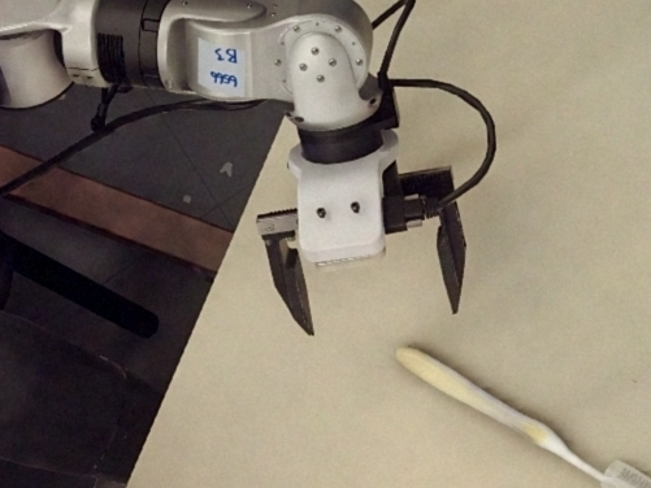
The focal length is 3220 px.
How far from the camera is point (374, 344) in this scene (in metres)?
2.022

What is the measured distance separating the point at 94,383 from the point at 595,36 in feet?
1.490

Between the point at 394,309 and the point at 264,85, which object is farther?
the point at 394,309

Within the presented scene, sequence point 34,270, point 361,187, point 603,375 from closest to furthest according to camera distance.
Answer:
point 361,187 → point 603,375 → point 34,270

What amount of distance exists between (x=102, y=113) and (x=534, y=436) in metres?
0.330

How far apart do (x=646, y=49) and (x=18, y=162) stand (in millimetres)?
925

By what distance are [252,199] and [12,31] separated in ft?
0.799

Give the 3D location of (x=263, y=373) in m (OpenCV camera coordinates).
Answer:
(-0.039, 0.082, 2.034)

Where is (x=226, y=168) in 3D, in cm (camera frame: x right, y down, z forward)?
(-8.9, -6.9, 290.9)

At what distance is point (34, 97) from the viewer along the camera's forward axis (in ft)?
6.287

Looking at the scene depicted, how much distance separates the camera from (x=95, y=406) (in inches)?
88.48

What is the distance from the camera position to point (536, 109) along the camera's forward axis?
203.3 centimetres

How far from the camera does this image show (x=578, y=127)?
2.024 m

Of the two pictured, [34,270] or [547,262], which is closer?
[547,262]

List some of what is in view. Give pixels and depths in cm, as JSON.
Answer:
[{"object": "toothbrush", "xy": [411, 361], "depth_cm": 200.1}]

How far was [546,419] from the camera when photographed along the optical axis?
1.986m

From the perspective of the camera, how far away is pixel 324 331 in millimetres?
2031

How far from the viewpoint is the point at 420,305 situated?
6.630 ft
